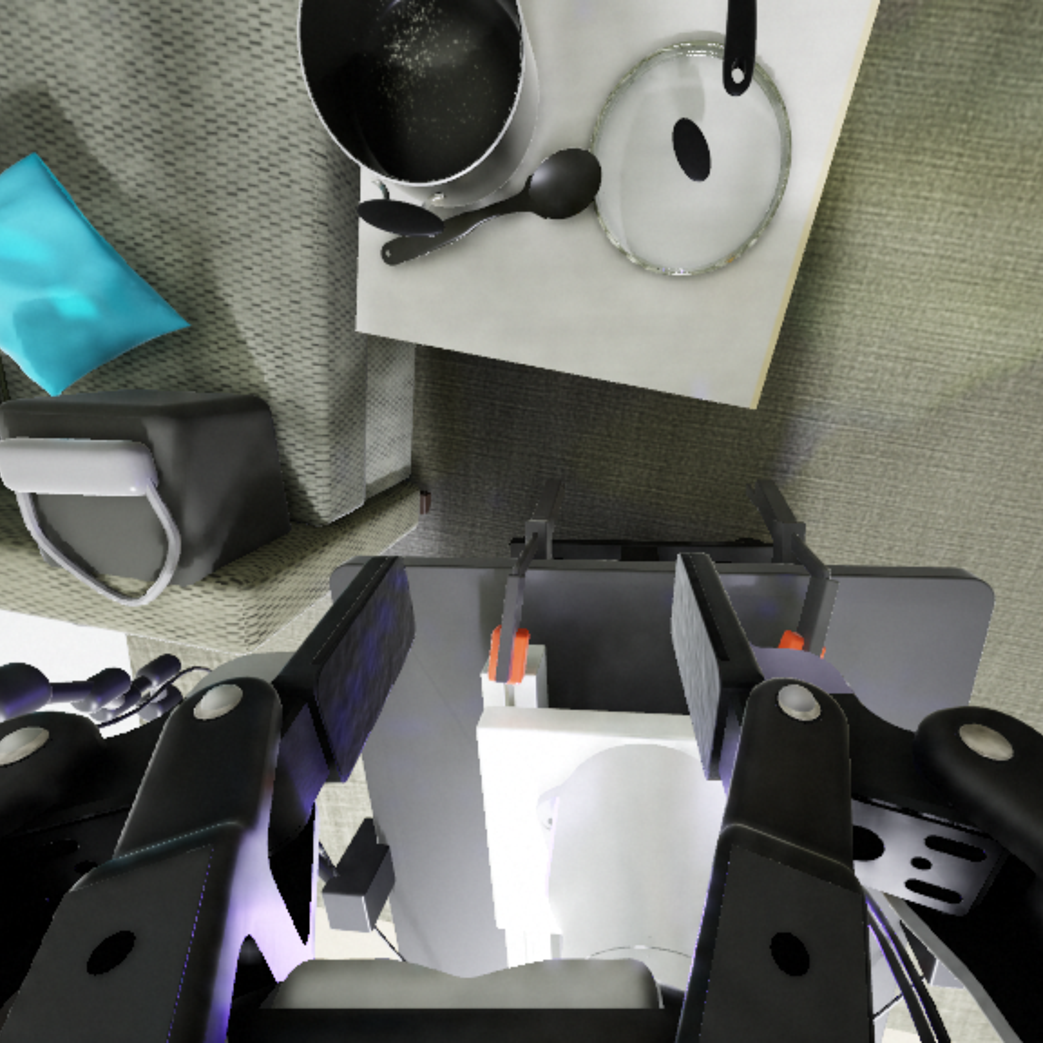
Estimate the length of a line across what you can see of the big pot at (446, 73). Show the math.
Real size ≈ 22.4 cm
Edges: (320, 118), (537, 118)
Size in the image = 537 - 320 = 217 px
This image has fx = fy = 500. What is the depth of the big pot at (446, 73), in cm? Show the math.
Distance from the camera = focal length · real size / size in the image = 500 · 22.4 / 217 = 51.6 cm
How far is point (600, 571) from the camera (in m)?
0.46
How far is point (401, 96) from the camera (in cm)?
58.3
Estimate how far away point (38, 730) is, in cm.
5.7
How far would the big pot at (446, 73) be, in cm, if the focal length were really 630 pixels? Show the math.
Distance from the camera = focal length · real size / size in the image = 630 · 22.4 / 217 = 65.0 cm
